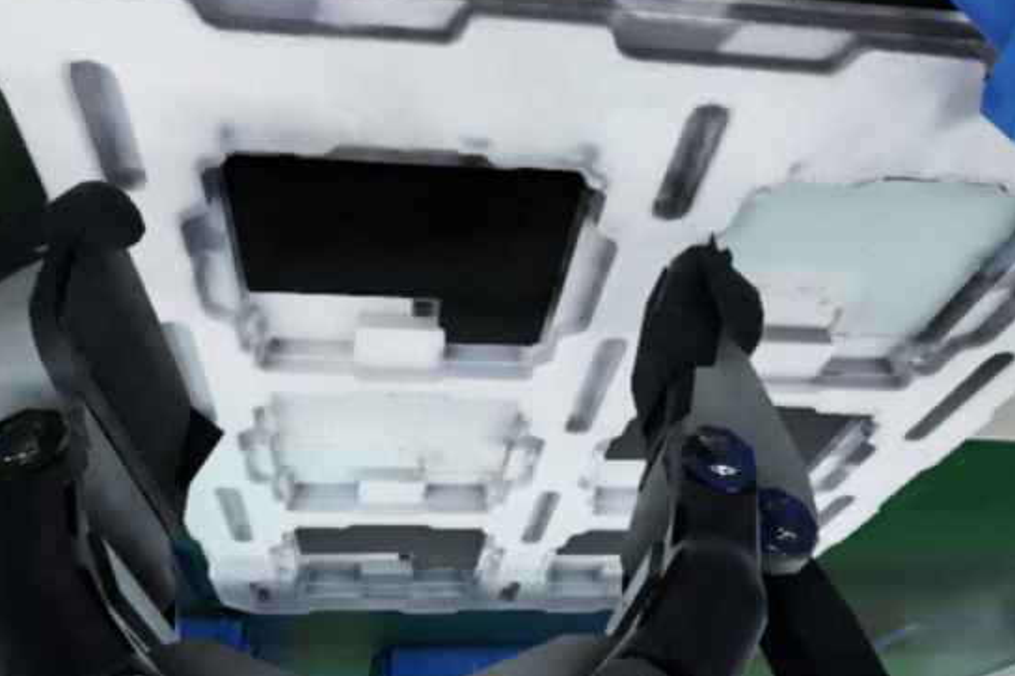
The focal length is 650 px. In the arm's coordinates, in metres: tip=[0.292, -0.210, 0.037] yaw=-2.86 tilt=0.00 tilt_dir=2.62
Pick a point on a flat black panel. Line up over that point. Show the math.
Flat black panel: pixel (395, 222)
Spot straight below the gripper: (415, 161)
Offset right in the picture ≈ -0.004 m
Offset up in the picture ≈ -0.014 m
Picture right, in the arm's axes = (cos(yaw), sin(yaw)) = (cos(-2.86), sin(-2.86)) = (-0.961, -0.278)
Picture up, in the arm's axes = (-sin(yaw), cos(yaw)) = (0.278, -0.961)
Move = offset right × picture right + offset up × picture up = -0.004 × (-0.961, -0.278) + (-0.014) × (0.278, -0.961) = (0.000, 0.015) m
Target = tip + move = (0.292, -0.210) + (0.000, 0.015) = (0.292, -0.195) m
Distance to move = √(0.000² + 0.015²) = 0.015 m
Lined up before the move (within 0.02 m)? 0.015 < 0.02, so yes
